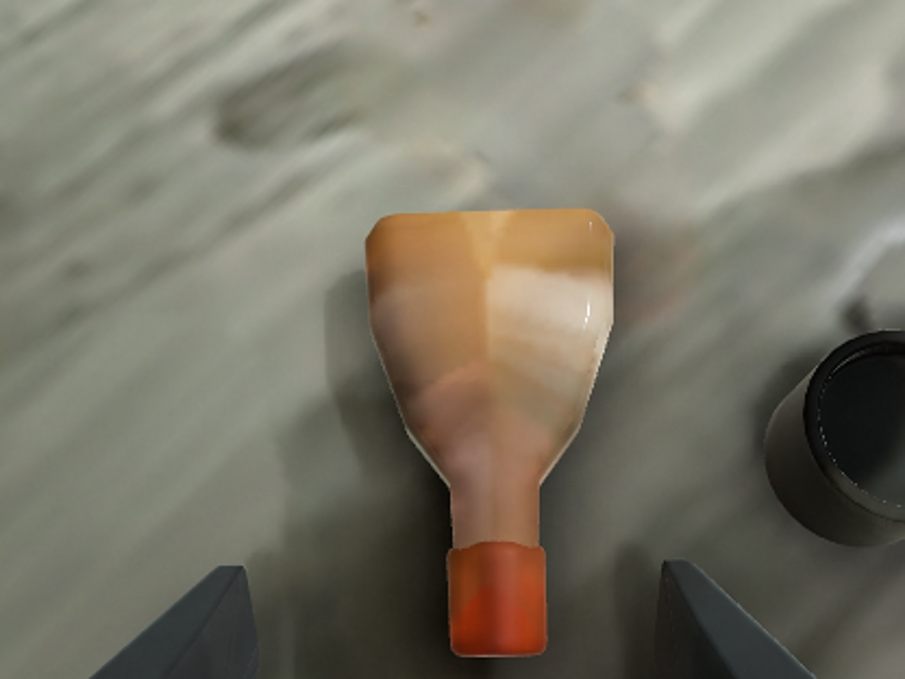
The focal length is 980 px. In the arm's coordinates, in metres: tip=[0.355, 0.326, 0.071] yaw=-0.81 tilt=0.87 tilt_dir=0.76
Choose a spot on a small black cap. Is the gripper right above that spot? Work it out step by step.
Small black cap: pixel (903, 447)
Going straight down, the gripper lands at: (456, 611)
Offset right in the picture ≈ 0.055 m
Offset up in the picture ≈ 0.018 m
Picture right, in the arm's axes = (cos(yaw), sin(yaw)) = (cos(-0.81), sin(-0.81)) = (0.689, -0.724)
Picture up, in the arm's axes = (-sin(yaw), cos(yaw)) = (0.724, 0.689)
Move = offset right · picture right + offset up · picture up = 0.055 · (0.689, -0.724) + 0.018 · (0.724, 0.689) = (0.051, -0.027) m
Target = tip + move = (0.355, 0.326) + (0.051, -0.027) = (0.406, 0.299) m
Length of the move = √(0.051² + (-0.027)²) = 0.058 m
Lined up (within 0.02 m)? 0.058 ≥ 0.02, so no
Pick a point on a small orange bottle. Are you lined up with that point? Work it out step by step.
Small orange bottle: pixel (531, 288)
Going straight down, the gripper lands at: (456, 611)
Offset right in the picture ≈ 0.011 m
Offset up in the picture ≈ 0.041 m
Picture right, in the arm's axes = (cos(yaw), sin(yaw)) = (cos(-0.81), sin(-0.81)) = (0.689, -0.724)
Picture up, in the arm's axes = (-sin(yaw), cos(yaw)) = (0.724, 0.689)
Move = offset right · picture right + offset up · picture up = 0.011 · (0.689, -0.724) + 0.041 · (0.724, 0.689) = (0.037, 0.020) m
Target = tip + move = (0.355, 0.326) + (0.037, 0.020) = (0.392, 0.346) m
Length of the move = √(0.037² + 0.020²) = 0.042 m
Lined up (within 0.02 m)? 0.042 ≥ 0.02, so no
